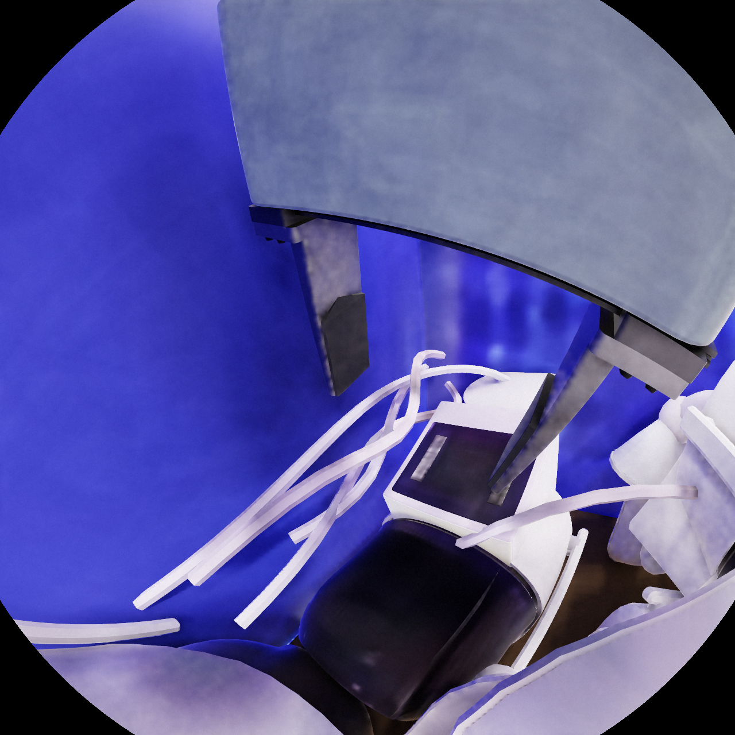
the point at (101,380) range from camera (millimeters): 76
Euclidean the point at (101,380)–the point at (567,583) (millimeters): 255
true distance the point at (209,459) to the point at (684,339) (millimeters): 163
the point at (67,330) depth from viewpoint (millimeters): 63
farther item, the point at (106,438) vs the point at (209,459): point at (209,459)
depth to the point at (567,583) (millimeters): 121
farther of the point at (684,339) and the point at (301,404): point at (301,404)
